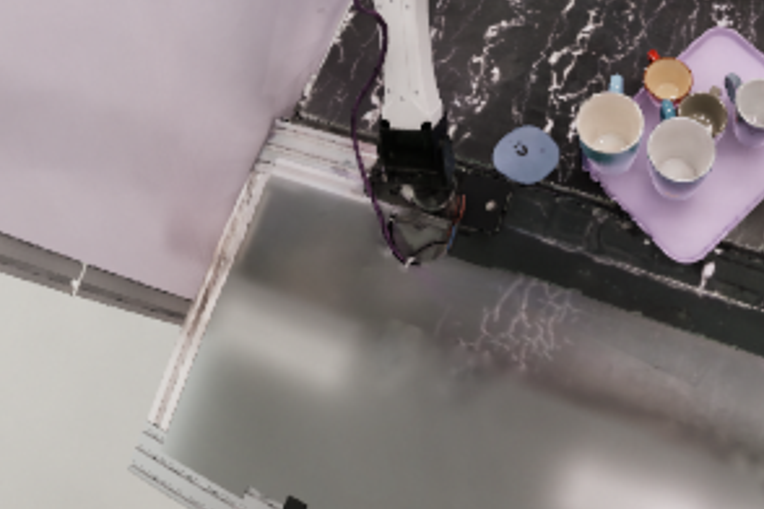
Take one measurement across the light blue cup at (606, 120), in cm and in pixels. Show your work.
Actual size ≈ 9.8 cm
Opposite edges: (593, 96), (631, 166)
Apparent size = √((631 − 593)² + (166 − 96)²) = 80 px
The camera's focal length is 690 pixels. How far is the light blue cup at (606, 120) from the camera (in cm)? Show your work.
Depth = focal length × actual size / apparent size = 690 × 9.8 / 80 = 84.5 cm
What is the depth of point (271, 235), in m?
1.017
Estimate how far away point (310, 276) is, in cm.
98.1
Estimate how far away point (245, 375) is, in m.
0.975
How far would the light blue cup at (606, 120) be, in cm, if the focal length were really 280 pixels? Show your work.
Depth = focal length × actual size / apparent size = 280 × 9.8 / 80 = 34.3 cm
